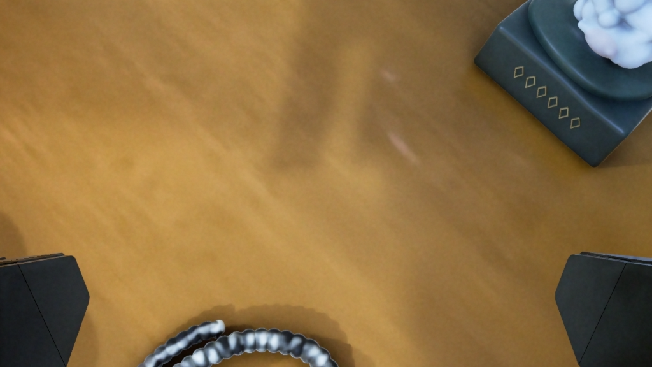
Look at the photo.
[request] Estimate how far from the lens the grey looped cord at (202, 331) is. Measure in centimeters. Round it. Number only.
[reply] 23
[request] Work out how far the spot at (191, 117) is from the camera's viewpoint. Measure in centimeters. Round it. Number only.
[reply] 28
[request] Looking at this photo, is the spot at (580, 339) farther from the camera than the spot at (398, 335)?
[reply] no
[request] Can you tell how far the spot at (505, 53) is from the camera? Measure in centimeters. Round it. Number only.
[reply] 29
